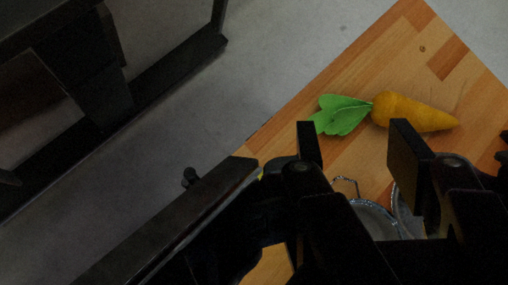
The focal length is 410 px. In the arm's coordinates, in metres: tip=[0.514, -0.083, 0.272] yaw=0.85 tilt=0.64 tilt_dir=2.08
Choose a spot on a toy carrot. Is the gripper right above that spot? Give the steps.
Toy carrot: pixel (383, 109)
Going straight down, the gripper lands at: (255, 179)
Error right in the image ≈ 0.133 m
Error up in the image ≈ 0.070 m
Image right, in the arm's axes = (cos(yaw), sin(yaw)) = (cos(0.85), sin(0.85)) = (0.660, 0.751)
Image up, in the arm's axes = (-sin(yaw), cos(yaw)) = (-0.751, 0.660)
Move = error right × image right + error up × image up = 0.133 × (0.660, 0.751) + 0.070 × (-0.751, 0.660) = (0.035, 0.146) m
Target = tip + move = (0.514, -0.083) + (0.035, 0.146) = (0.549, 0.063) m
Length of the move = √(0.035² + 0.146²) = 0.150 m
Lined up (within 0.02 m)? 0.150 ≥ 0.02, so no
